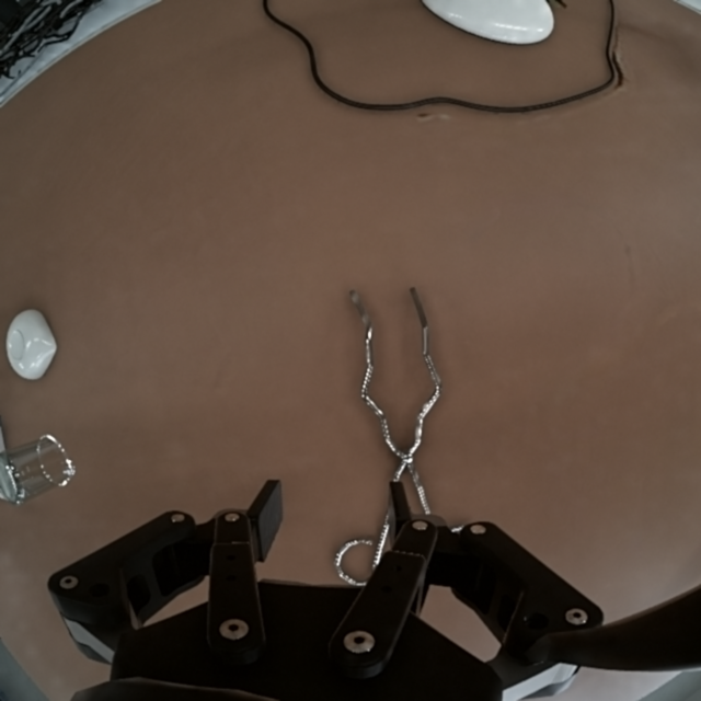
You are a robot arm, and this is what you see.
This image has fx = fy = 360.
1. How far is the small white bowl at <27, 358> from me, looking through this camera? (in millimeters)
The depth is 235 mm.
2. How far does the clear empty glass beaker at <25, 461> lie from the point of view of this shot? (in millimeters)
Depth: 209 mm.
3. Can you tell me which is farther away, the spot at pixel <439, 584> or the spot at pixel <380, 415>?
My answer is the spot at pixel <380, 415>.
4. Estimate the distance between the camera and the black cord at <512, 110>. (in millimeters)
It's 225 mm away.
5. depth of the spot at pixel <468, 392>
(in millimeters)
244 mm or so.
